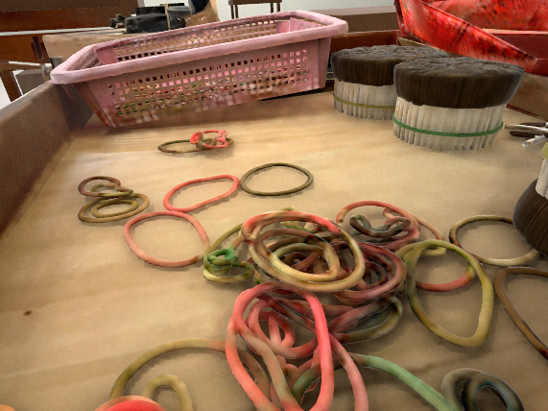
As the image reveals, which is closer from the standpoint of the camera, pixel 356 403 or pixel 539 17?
pixel 356 403

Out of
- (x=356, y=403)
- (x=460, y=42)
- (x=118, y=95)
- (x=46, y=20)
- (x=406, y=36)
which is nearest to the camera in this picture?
(x=356, y=403)

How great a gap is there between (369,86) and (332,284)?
21.3 cm

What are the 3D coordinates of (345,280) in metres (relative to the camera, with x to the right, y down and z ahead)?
(0.021, 0.022, 0.102)

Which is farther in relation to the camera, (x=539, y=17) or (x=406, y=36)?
(x=406, y=36)

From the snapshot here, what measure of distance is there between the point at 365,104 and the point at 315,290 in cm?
21.6

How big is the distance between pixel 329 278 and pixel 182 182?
0.11 m

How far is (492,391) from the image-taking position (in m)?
0.08

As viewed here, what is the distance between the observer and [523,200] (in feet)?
0.45

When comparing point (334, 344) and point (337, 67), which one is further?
point (337, 67)

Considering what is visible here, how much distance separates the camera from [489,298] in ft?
0.36

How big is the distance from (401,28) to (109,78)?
36.0 cm

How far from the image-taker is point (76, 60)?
0.944ft

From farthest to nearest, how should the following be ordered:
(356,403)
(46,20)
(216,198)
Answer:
1. (46,20)
2. (216,198)
3. (356,403)

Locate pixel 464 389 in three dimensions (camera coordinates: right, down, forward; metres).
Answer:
(0.045, 0.043, 0.082)

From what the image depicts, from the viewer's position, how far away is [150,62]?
0.25 metres

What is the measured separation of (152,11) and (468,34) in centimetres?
85.2

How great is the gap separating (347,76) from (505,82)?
112 mm

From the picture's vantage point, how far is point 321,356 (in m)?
0.08

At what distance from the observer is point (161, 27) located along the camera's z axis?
2.914 feet

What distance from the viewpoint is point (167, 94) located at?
0.913 feet

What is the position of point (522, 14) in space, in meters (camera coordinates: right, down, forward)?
(0.211, -0.162, 0.301)

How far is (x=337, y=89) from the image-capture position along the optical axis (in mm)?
304
